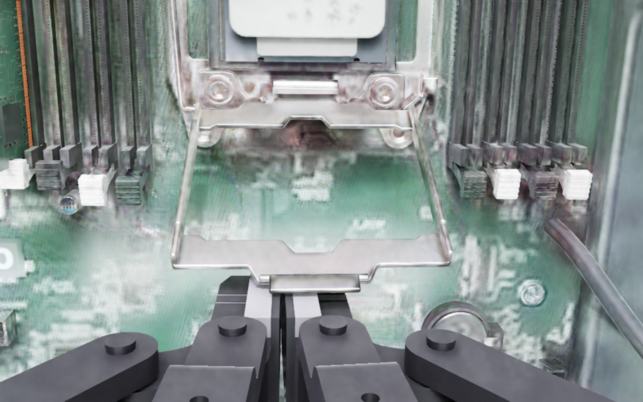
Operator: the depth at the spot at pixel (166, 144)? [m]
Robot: 0.193m
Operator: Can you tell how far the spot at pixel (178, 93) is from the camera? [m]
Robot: 0.182m
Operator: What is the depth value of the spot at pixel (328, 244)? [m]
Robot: 0.204m
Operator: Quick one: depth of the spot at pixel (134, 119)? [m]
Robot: 0.187m
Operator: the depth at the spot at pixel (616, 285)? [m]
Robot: 0.195m
